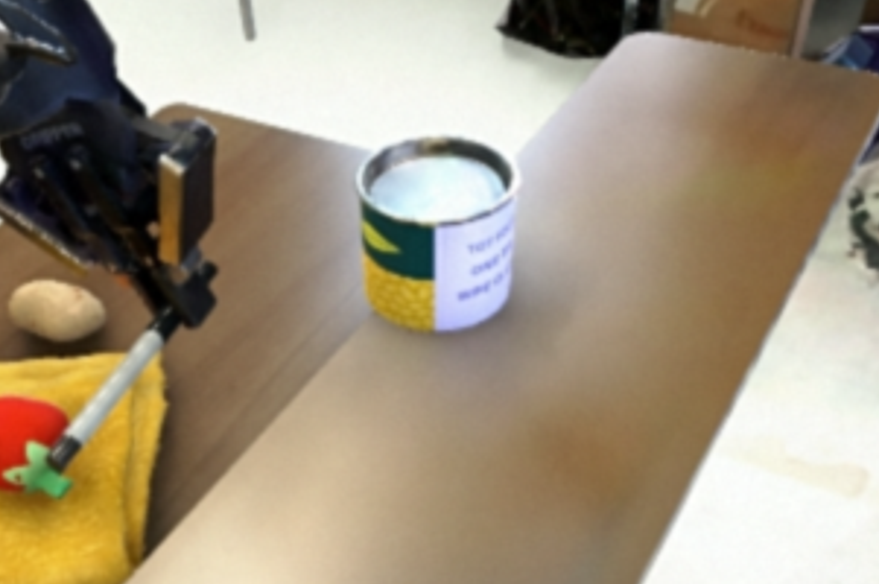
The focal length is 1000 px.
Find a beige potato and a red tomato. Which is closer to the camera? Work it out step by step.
Beige potato: at (65, 308), depth ~ 61.9 cm
Red tomato: at (16, 465), depth ~ 49.0 cm
Compare the depths: 49.0 < 61.9
Answer: red tomato
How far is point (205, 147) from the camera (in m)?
0.420
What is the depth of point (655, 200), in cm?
47.6
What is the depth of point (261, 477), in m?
0.371
